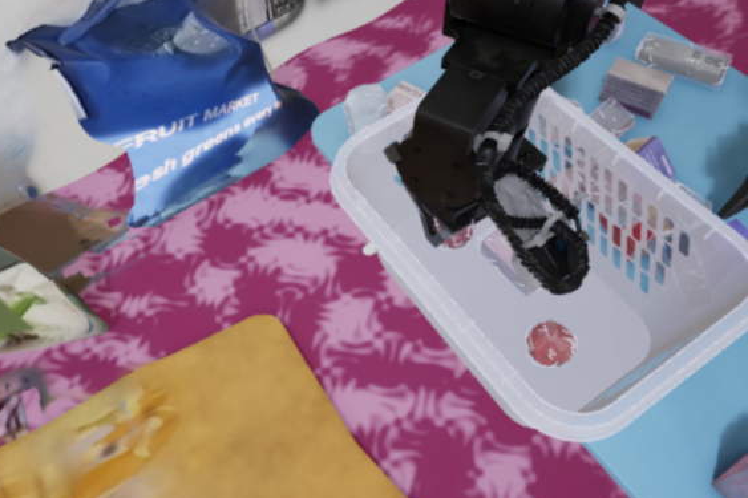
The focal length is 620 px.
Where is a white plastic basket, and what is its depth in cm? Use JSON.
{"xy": [718, 315], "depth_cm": 42.1}
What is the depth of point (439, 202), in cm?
39.5
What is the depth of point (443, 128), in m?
0.348
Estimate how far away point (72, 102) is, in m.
0.797
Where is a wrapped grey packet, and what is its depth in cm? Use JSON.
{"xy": [667, 52], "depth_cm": 66.4}
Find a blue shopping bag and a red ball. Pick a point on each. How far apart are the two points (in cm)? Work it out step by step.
Blue shopping bag: at (161, 59), depth ~ 82.7 cm
Red ball: at (541, 348), depth ~ 48.7 cm
Gap across the image ~ 50.7 cm
Depth gap = 82.7 - 48.7 = 34.0 cm
Total distance = sqrt(gap across the image**2 + depth gap**2) = sqrt(50.7**2 + 34.0**2) = 61.0 cm
